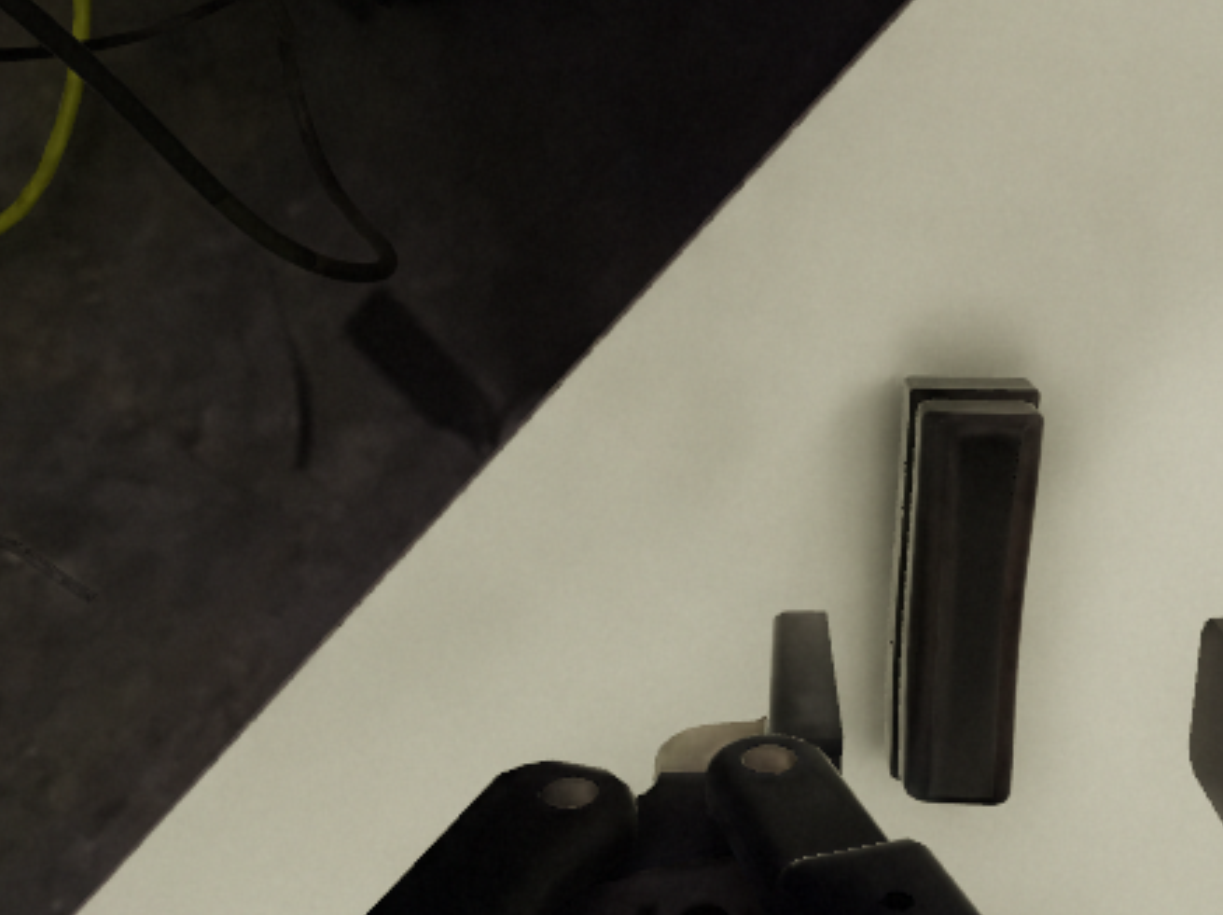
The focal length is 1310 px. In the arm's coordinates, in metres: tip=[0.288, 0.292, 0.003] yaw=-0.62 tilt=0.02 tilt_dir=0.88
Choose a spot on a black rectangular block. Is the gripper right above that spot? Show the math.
Black rectangular block: pixel (975, 656)
Spot straight below the gripper: (974, 597)
Error right in the picture ≈ 0.001 m
Error up in the picture ≈ -0.009 m
Picture right, in the arm's axes = (cos(yaw), sin(yaw)) = (cos(-0.62), sin(-0.62)) = (0.814, -0.581)
Picture up, in the arm's axes = (-sin(yaw), cos(yaw)) = (0.581, 0.814)
Move = error right × picture right + error up × picture up = 0.001 × (0.814, -0.581) + (-0.009) × (0.581, 0.814) = (-0.004, -0.008) m
Target = tip + move = (0.288, 0.292) + (-0.004, -0.008) = (0.284, 0.284) m
Length of the move = √((-0.004)² + (-0.008)²) = 0.009 m
Lined up (within 0.02 m)? 0.009 < 0.02, so yes
